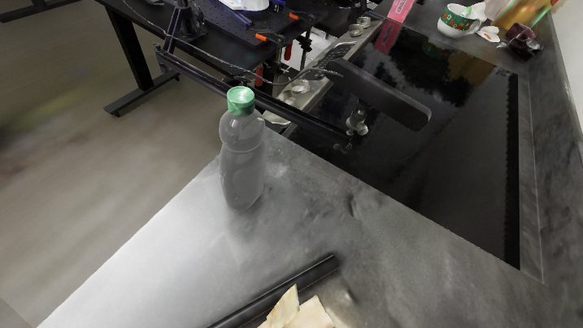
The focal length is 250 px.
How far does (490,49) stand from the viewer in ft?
3.27

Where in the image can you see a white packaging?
[488,33]

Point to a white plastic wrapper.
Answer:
(485, 8)

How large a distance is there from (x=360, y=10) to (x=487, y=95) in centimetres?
51.7

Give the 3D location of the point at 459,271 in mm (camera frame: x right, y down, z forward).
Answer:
(296, 189, 434)

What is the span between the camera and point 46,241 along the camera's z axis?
1.18 m

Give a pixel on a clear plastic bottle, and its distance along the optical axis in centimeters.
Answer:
(250,131), 29.1 centimeters

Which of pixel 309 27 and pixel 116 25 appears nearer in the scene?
pixel 309 27

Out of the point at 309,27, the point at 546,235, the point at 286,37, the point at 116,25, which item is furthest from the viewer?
the point at 116,25

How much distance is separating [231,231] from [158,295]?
0.420ft

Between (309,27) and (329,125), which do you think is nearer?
(329,125)

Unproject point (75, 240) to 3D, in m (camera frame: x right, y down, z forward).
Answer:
(-1.039, 0.370, 1.199)

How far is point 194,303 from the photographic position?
34.8cm

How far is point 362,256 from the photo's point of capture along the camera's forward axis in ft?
1.39

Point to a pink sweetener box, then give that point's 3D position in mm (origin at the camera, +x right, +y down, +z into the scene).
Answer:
(401, 1), at (427, -632, 954)

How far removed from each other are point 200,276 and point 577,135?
0.85 m

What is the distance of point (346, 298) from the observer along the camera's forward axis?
0.38 m

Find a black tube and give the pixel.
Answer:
(303, 282)

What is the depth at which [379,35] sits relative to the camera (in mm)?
900

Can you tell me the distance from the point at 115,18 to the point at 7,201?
108.2cm

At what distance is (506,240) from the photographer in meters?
0.49

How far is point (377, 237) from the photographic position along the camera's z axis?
44.7cm
